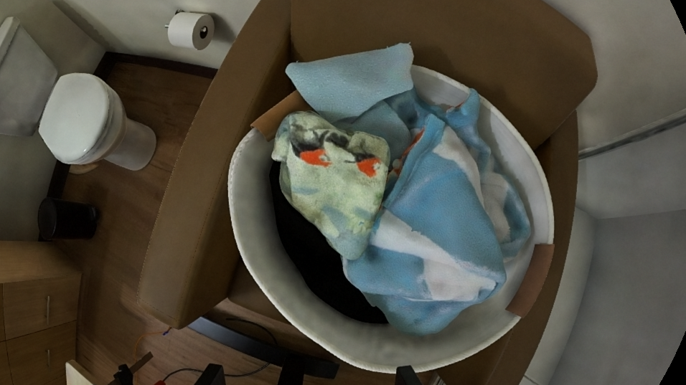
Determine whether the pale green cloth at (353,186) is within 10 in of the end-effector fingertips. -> Yes.
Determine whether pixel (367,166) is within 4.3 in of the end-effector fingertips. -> No.
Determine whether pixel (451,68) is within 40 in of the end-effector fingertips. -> Yes.
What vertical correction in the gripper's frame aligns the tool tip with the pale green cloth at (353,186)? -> 4.7 in up.
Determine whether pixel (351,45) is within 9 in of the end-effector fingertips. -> No.
